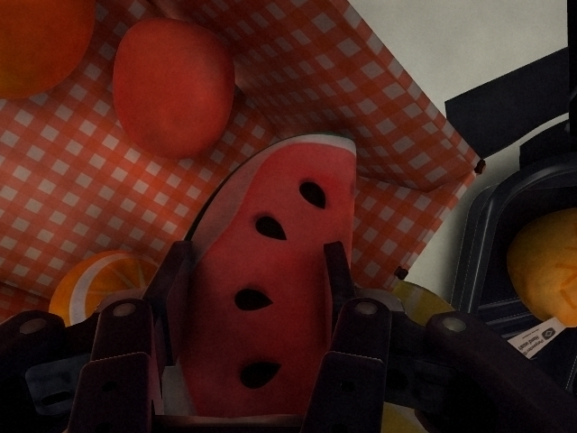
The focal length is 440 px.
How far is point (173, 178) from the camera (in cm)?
20.5
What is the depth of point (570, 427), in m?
0.07
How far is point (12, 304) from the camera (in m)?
0.19
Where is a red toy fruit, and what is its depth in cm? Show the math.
Position in the image: (195, 96)
Endpoints: (158, 156), (185, 21)
Size in pixels = √((185 - 158)² + (156 - 21)²) = 138 px
Physical size ≈ 4.9 cm
Distance from the camera = focal length · physical size / size in pixels = 440 · 4.9 / 138 = 15.6 cm
